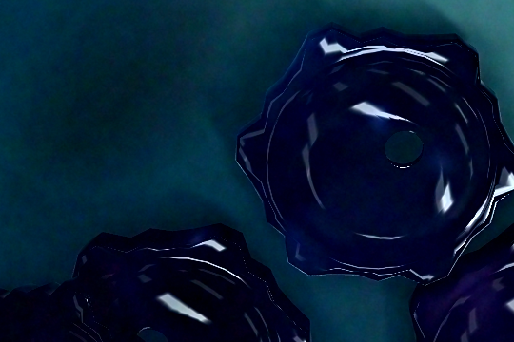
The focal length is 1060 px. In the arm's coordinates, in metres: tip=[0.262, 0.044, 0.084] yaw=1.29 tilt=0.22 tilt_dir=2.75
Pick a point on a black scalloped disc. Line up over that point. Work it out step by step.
Black scalloped disc: pixel (320, 180)
Going straight down, the gripper lands at: (318, 109)
Error right in the image ~ 0.000 m
Error up in the image ~ -0.011 m
Image right, in the arm's axes = (cos(yaw), sin(yaw)) = (cos(1.29), sin(1.29)) = (0.277, 0.961)
Image up, in the arm's axes = (-sin(yaw), cos(yaw)) = (-0.961, 0.277)
Move = error right * image right + error up * image up = 0.000 * (0.277, 0.961) + (-0.011) * (-0.961, 0.277) = (0.011, -0.003) m
Target = tip + move = (0.262, 0.044) + (0.011, -0.003) = (0.273, 0.041) m
Distance to move = sqrt(0.011**2 + (-0.003)**2) = 0.011 m
Lined up already (within 0.02 m)? 0.011 < 0.02, so yes
